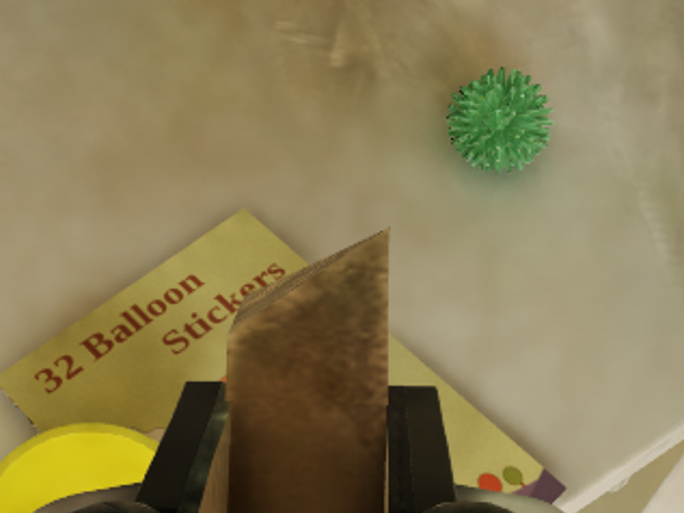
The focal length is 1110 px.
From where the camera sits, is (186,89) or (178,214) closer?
(178,214)

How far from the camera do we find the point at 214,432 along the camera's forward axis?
0.13 meters

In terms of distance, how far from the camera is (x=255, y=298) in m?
0.16

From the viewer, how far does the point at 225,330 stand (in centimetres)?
36.0

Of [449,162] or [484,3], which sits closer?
[449,162]

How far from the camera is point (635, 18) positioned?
1.561 ft

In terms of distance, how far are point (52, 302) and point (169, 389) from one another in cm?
5.1

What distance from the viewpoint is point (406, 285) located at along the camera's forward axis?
1.250 feet

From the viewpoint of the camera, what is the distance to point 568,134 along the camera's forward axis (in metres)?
0.43

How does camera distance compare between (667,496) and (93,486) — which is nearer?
(93,486)

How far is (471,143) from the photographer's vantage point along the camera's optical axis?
0.40 m

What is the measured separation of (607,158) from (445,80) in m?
0.07

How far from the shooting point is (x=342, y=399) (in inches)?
5.44

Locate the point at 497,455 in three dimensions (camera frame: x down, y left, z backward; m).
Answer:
(0.060, -0.047, -0.340)

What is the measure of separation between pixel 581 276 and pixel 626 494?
0.31 meters

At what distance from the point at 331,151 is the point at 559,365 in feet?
0.38

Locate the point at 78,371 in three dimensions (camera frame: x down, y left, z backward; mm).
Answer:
(35, 81, -346)
